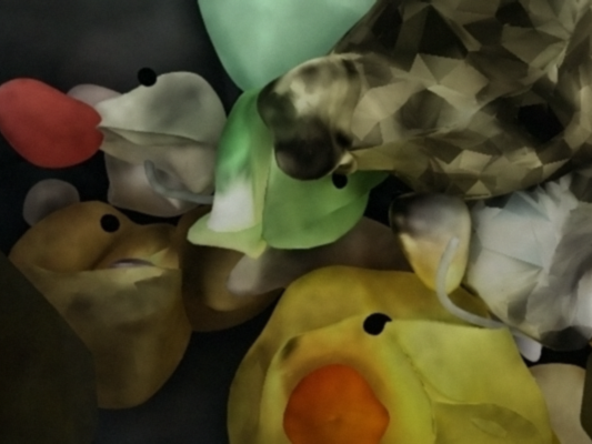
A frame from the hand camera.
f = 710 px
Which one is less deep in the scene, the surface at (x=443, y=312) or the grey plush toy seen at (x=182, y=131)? The surface at (x=443, y=312)
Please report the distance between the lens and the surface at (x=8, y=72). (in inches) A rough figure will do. Approximately 6 in
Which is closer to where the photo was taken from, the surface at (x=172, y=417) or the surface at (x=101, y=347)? The surface at (x=101, y=347)
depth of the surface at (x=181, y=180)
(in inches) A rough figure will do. Approximately 6 in
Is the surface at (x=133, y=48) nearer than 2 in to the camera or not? No
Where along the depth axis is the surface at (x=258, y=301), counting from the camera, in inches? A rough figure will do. Approximately 6 in
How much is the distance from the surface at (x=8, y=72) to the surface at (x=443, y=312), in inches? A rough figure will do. Approximately 4 in
